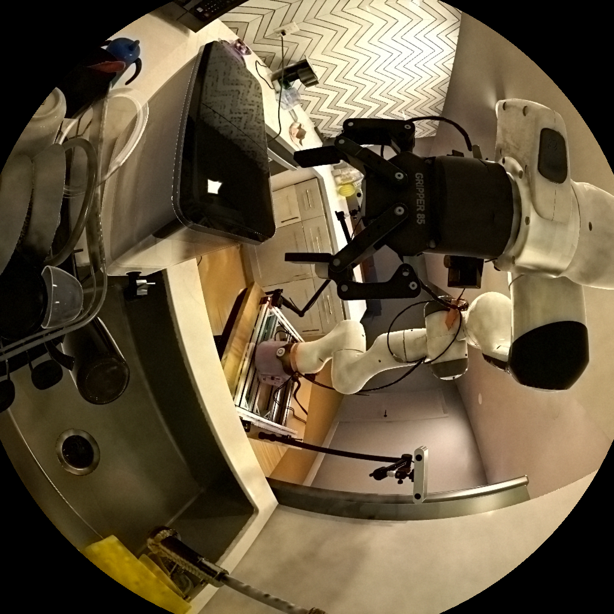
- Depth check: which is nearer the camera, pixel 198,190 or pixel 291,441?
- Pixel 198,190
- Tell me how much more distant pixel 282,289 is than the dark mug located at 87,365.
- 86.9 centimetres
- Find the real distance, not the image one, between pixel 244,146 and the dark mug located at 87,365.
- 26.8 centimetres
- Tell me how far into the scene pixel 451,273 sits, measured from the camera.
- 20.7 centimetres
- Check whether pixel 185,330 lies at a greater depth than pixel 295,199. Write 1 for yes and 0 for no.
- 0
